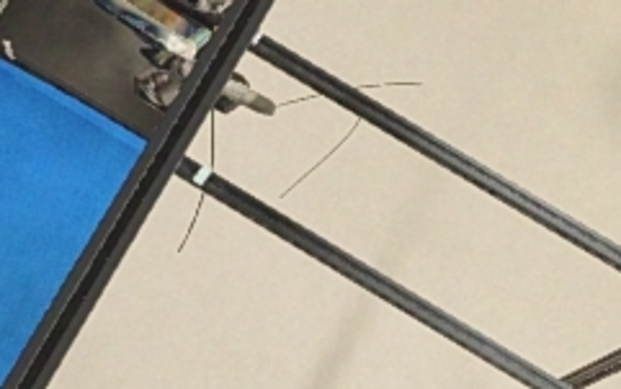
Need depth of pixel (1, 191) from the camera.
Somewhere near 2.01 m.
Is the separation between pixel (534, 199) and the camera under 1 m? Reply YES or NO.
NO
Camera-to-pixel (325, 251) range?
Around 2.08 m.
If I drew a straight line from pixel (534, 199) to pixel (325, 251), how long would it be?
About 0.25 m.
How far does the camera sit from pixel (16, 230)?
About 2.00 m from the camera.
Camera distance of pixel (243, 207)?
Pixel (243, 207) sits about 2.06 m away.
